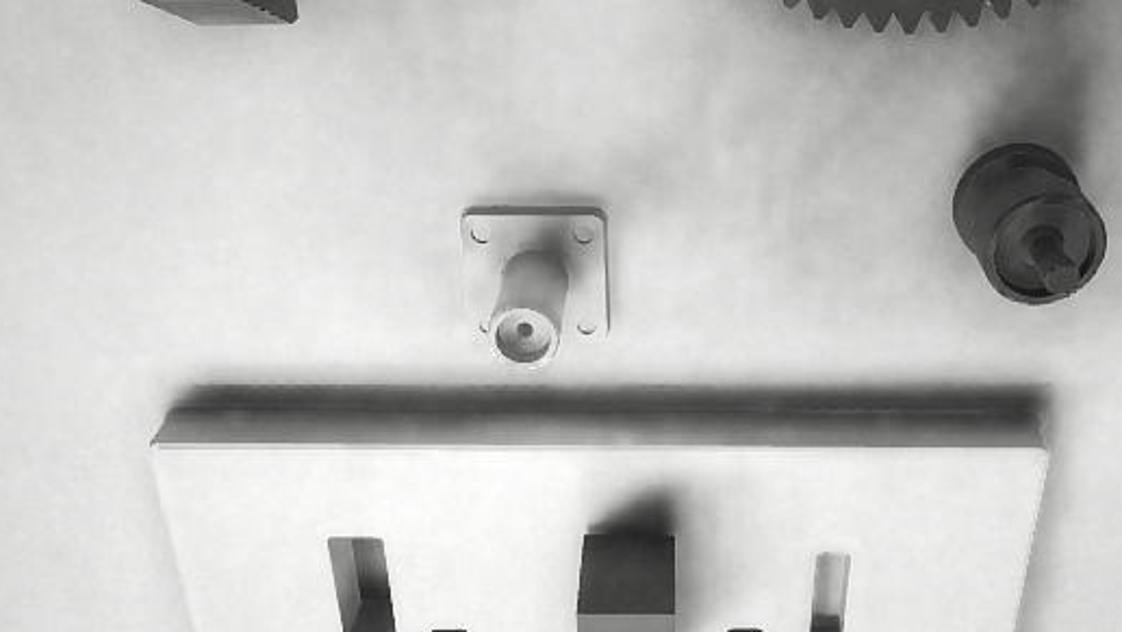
I'd like the distance from the camera to the grey rectangular block at (626, 613). No need to be exact.
0.15 meters or so.
Let me know whether the dark grey stepped cylinder at (1034, 235) exceeds 0.03 meters in width. (yes/no)
No
